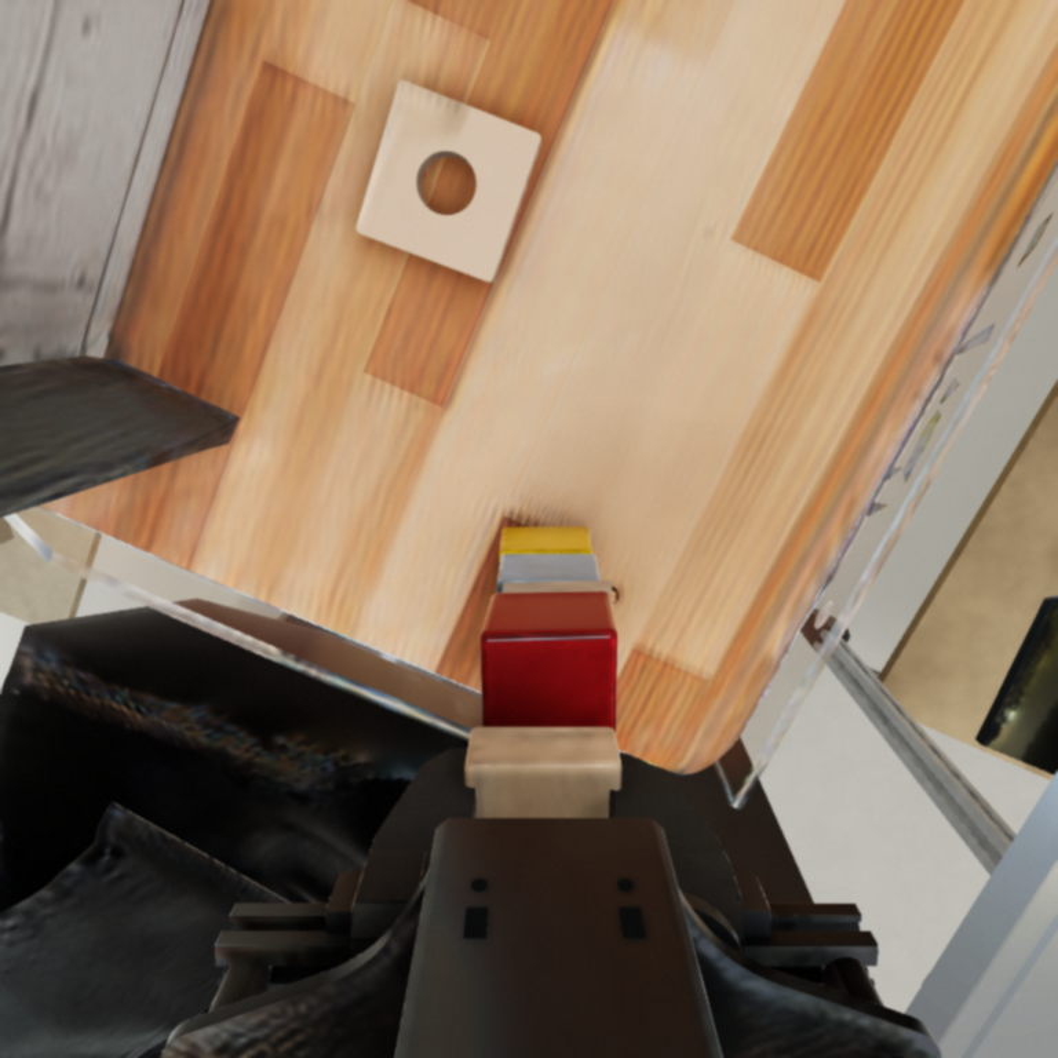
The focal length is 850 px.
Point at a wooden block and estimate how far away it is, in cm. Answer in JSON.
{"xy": [493, 159], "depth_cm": 24.8}
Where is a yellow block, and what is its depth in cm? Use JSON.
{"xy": [557, 537], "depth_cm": 27.1}
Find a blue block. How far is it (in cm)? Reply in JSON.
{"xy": [554, 572], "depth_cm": 23.9}
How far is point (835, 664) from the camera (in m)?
0.73
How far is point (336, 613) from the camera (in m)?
0.30
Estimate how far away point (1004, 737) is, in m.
0.30
